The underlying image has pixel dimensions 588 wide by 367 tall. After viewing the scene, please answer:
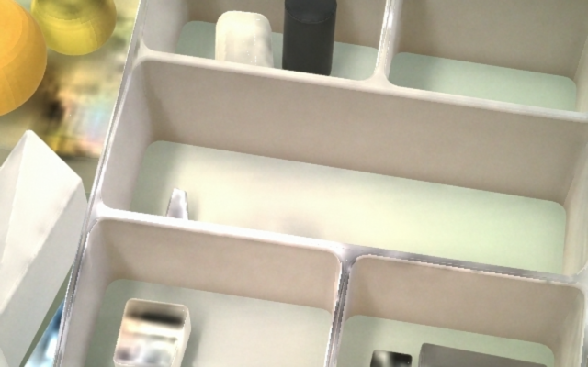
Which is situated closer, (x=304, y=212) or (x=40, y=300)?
(x=40, y=300)

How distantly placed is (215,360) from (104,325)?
0.102 feet

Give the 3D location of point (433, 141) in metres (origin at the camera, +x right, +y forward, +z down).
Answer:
(0.038, 0.340, -0.011)

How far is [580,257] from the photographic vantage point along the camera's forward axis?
1.029 feet

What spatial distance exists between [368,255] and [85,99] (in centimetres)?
9.5

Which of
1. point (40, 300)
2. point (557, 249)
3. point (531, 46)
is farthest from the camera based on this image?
point (531, 46)

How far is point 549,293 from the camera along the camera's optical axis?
30.5cm

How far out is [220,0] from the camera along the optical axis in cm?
37.9

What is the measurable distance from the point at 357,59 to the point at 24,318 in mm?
131

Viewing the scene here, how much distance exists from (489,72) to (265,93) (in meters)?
0.082

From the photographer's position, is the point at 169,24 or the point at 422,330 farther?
the point at 169,24

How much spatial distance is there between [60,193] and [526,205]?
0.129 meters

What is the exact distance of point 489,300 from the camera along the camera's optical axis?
314 millimetres

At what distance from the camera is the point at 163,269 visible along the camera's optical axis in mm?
329

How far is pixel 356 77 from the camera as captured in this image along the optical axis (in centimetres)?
37.9

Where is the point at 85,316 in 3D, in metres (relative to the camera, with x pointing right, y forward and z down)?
(-0.052, 0.317, 0.033)

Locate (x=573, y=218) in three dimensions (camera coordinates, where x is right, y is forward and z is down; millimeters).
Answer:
(75, 337, 9)

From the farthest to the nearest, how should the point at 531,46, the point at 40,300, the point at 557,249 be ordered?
the point at 531,46, the point at 557,249, the point at 40,300

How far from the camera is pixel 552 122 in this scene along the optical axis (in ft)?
1.061

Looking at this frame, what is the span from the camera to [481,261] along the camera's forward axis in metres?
0.344

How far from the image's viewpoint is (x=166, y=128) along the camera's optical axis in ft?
1.173

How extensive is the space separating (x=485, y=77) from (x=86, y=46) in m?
0.120

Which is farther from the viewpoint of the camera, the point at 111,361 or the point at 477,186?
the point at 477,186
